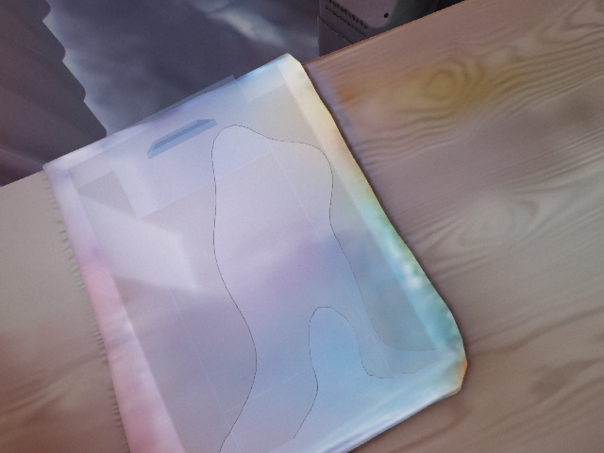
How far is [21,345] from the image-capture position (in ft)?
1.581

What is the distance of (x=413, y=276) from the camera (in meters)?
0.454

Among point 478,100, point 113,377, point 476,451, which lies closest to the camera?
point 476,451

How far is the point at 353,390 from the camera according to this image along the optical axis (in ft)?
1.418

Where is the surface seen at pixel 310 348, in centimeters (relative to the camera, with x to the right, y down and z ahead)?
(0.9, 13.0, 44.4)

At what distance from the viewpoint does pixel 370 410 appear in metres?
0.427

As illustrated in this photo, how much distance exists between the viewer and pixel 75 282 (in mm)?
489

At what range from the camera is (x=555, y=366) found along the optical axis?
436 millimetres

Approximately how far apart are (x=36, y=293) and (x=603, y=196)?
664 millimetres

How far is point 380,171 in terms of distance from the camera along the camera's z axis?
0.488 m

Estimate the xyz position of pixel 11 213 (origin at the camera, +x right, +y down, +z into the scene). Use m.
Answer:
(-0.358, -0.016, 0.513)

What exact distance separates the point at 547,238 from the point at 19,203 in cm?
62.7

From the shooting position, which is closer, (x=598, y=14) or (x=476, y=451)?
(x=476, y=451)

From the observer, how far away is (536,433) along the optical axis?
42.5 centimetres

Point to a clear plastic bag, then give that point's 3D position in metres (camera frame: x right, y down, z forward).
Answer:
(233, 321), at (-0.075, 0.104, 0.454)

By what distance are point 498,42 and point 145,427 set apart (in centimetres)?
60.4

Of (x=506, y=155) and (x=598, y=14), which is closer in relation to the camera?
(x=506, y=155)

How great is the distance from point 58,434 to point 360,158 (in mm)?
461
